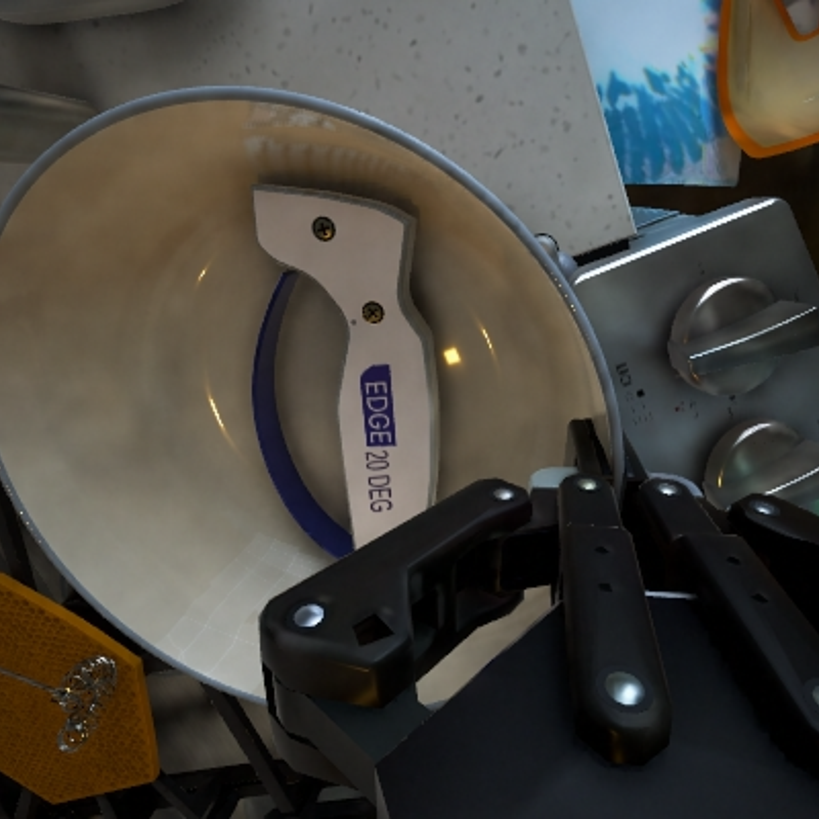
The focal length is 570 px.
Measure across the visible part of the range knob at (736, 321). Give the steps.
Actual size ≈ 5.0 cm
Edge pixels: (710, 280), (770, 374)
Size in pixels = √((770 − 710)² + (374 − 280)²) = 112 px
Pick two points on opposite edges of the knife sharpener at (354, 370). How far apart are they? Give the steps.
Actual size ≈ 6.3 cm
Edge pixels: (251, 372), (435, 370)
Size in pixels = √((435 − 251)² + (372 − 370)²) = 184 px
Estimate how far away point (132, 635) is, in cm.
18.2
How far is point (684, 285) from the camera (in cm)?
24.8
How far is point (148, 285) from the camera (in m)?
0.19
